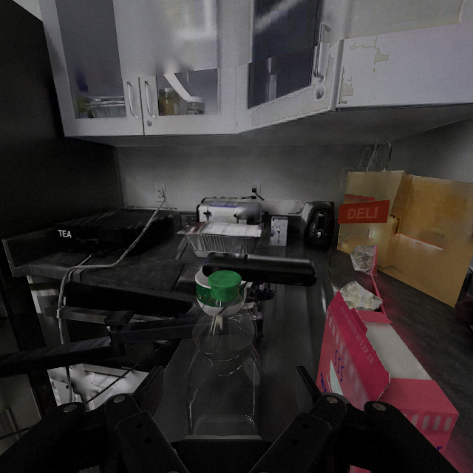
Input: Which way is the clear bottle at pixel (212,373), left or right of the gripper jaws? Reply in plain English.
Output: left
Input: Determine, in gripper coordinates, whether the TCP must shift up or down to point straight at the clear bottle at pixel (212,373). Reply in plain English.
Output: Shift down.
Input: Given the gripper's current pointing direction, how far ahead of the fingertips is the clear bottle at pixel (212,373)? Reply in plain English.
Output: 0.046 m from the fingertips.
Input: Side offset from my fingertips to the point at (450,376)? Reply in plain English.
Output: Close to 0.359 m to the right.
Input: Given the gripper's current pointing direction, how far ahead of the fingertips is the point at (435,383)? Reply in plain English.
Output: Close to 0.023 m.
